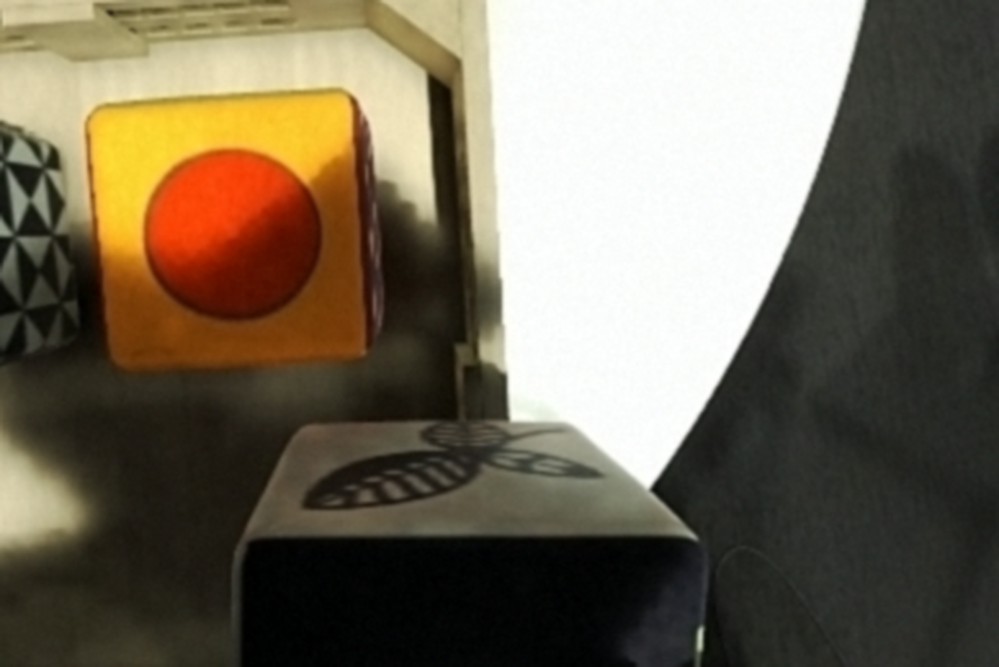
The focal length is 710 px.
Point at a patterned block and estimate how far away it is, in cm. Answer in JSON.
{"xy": [281, 253], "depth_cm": 20.1}
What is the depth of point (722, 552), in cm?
104.8
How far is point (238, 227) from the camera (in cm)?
20.1
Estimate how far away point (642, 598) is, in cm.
11.4
